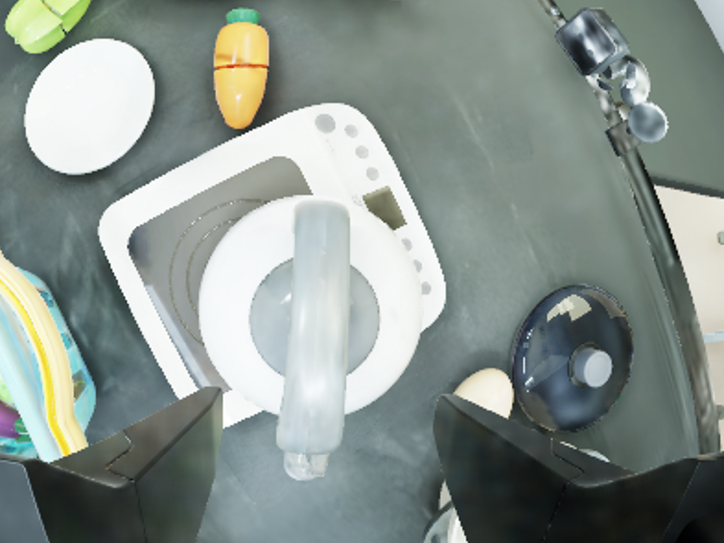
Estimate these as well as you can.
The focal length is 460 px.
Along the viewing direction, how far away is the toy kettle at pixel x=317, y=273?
15.2 cm

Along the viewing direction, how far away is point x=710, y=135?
61.1 cm

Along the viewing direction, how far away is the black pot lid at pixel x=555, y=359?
31.2 cm

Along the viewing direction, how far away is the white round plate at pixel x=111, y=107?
27.6 cm

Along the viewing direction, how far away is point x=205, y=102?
28.9 cm

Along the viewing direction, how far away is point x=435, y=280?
29.0 cm

